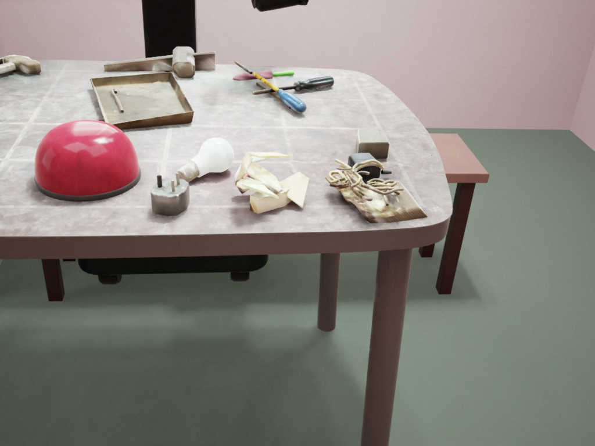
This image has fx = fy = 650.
true distance the white light bulb @ <207, 160> to the surface at <217, 76> ... 0.5 m
the red dome @ <82, 144> camera distance ... 0.9 m
the white light bulb @ <207, 160> camera range ... 1.0 m
the black handled screwdriver @ <297, 87> depth (from camera) ... 1.4 m
camera depth of the metal tray @ <144, 104> ... 1.3 m
range to the surface at <40, 75> ... 1.4 m
the surface at <39, 150> or the surface at <343, 152> nearer camera ... the surface at <39, 150>
distance from camera to the surface at <194, 97> ... 1.3 m
